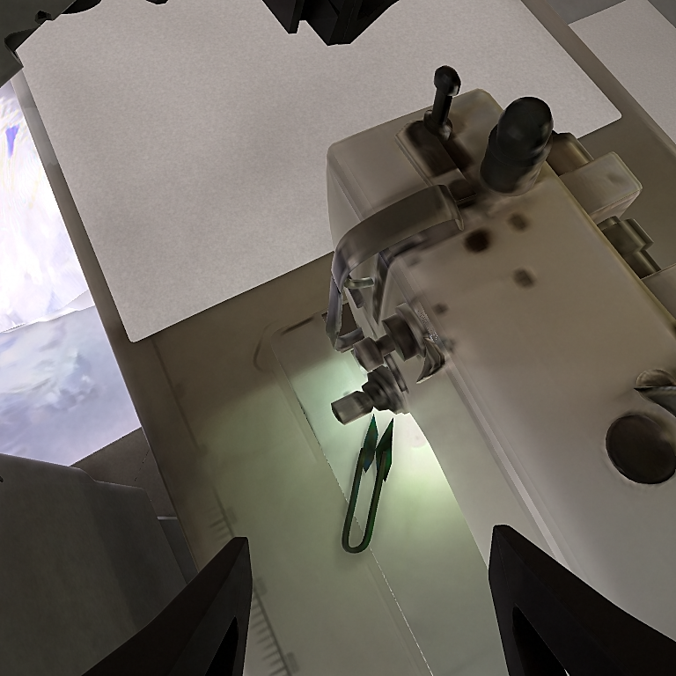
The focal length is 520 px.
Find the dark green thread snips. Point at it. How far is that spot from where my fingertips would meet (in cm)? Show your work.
Where the fingertips would meet: at (368, 555), depth ≈ 10.7 cm
Dark green thread snips: at (364, 457), depth ≈ 37.0 cm
Ahead = object depth - fingertip depth = 37.0 - 10.7 = 26.3 cm
Right of the fingertips ≈ 1.3 cm
Down from the fingertips ≈ 4.0 cm
Straight-line distance = √(ahead² + right² + down²) = √(26.3² + 1.3² + 4.0²) = 26.6 cm
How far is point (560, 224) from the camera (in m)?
0.19
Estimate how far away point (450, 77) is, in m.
0.17
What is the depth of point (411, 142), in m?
0.20
